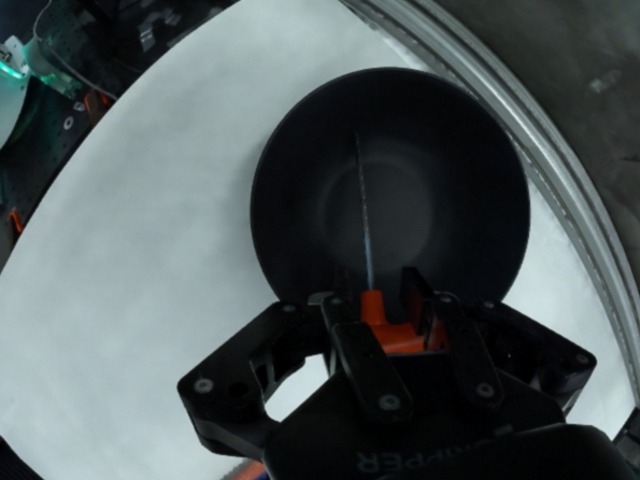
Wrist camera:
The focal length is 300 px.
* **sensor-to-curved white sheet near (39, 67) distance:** 21 centimeters.
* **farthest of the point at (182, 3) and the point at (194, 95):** The point at (182, 3).
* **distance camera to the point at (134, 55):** 29 centimeters.
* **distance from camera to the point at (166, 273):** 22 centimeters.
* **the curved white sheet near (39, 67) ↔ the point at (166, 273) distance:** 35 centimeters.
